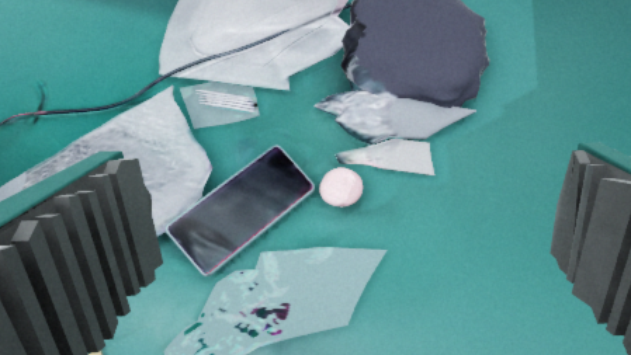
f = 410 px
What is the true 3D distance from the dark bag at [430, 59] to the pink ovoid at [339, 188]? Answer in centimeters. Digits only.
21.4
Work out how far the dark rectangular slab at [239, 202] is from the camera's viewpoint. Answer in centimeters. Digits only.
48.8
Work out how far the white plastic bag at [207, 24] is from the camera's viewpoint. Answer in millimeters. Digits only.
601
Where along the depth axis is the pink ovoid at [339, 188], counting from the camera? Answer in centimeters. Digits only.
48.3
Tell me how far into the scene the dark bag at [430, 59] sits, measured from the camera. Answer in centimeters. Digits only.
52.8
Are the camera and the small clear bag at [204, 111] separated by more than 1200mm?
no
